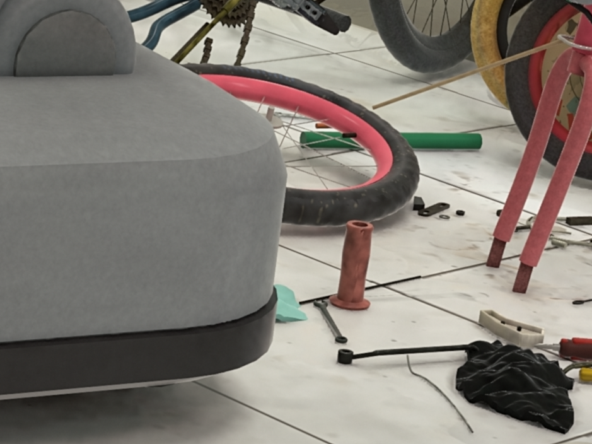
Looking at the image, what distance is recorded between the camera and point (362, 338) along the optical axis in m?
2.523

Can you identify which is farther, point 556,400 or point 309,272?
point 309,272

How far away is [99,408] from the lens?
2256 mm

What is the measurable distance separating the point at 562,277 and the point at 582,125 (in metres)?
0.210

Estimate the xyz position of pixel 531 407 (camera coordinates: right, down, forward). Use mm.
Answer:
(218, 172, 2365)

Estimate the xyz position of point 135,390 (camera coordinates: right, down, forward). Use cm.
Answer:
(-14.6, 15.3, 230.9)

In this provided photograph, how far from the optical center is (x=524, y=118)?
3194mm

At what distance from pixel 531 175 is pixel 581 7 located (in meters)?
0.604

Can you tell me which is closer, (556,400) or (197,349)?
(197,349)

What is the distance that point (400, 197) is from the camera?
2901 millimetres

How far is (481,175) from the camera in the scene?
3.177 m

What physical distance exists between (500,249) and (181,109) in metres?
0.698

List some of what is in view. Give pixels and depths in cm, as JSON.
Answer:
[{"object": "red handlebar grip", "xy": [353, 295], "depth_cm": 260.4}, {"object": "black cloth", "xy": [507, 375], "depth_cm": 240.4}, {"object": "pink rim wheel", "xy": [403, 162], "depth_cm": 296.5}]

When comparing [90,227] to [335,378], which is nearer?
[90,227]

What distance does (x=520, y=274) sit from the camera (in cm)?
272.2

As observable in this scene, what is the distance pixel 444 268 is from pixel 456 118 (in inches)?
27.27

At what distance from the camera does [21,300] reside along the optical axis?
2.063 meters

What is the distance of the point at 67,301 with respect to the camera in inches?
82.14
